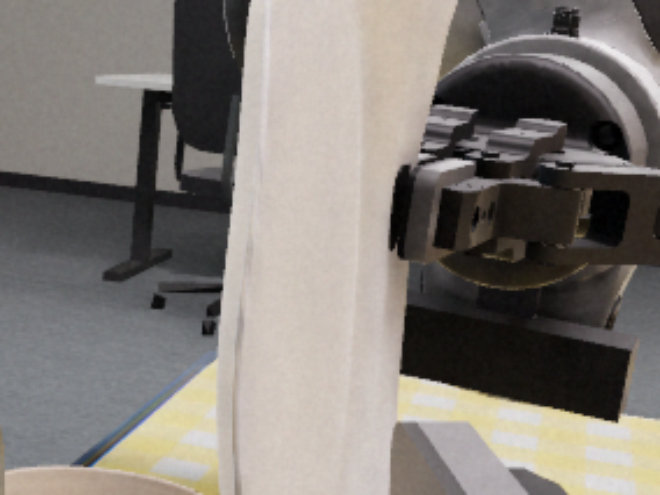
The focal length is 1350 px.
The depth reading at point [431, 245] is 320 mm.
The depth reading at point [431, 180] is 314 mm.
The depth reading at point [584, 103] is 426 mm.
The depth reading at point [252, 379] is 184 mm.
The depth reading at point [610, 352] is 457 mm.
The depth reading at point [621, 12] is 527 mm.
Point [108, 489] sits 531 mm from the camera.
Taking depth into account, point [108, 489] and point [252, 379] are 364 mm apart.
